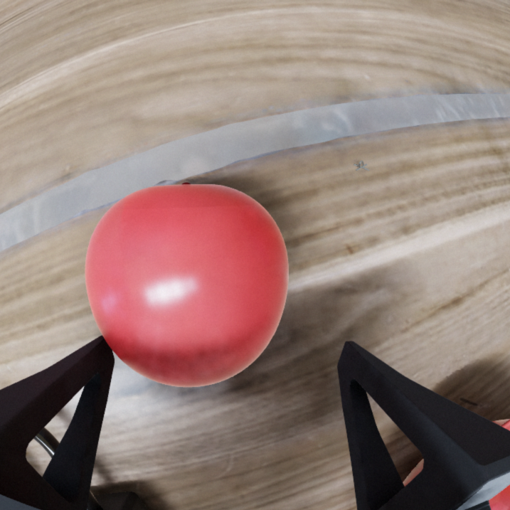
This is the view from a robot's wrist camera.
The sideways and vertical offset from the gripper's axis to the spot at x=470, y=186 is 15.6cm to the right and 5.0cm up.
Measured sideways from the fingers, the position of the spot at x=489, y=139 is 18.6cm to the right.
The fingertips would draw even with the spot at x=489, y=139 after a forward move of 10.4cm.
Measured sideways from the fingers, the position of the spot at x=454, y=206 is 13.8cm to the right.
Seen from the wrist camera, the spot at x=454, y=206 sits off the gripper axis vertically, at 3.7cm up.
